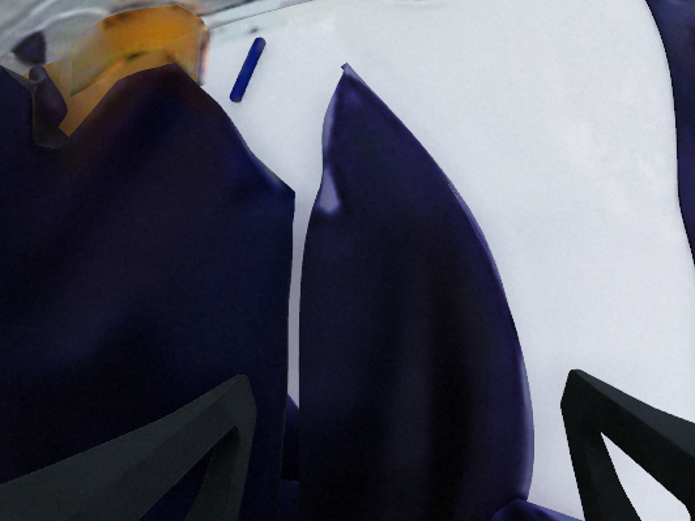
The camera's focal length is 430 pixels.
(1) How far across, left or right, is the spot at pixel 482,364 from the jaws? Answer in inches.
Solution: Right: 1.0 in
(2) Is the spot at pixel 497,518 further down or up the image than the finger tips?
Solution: Down
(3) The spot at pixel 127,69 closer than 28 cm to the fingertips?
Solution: Yes
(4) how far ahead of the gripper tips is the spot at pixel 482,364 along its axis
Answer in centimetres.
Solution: ~2.5 cm
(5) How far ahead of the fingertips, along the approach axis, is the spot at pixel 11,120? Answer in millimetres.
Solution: ~38 mm
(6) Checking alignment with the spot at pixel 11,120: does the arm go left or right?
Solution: Left
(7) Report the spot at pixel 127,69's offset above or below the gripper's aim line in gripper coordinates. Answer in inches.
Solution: Up: 3.8 in
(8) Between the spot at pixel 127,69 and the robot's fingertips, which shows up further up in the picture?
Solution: The spot at pixel 127,69
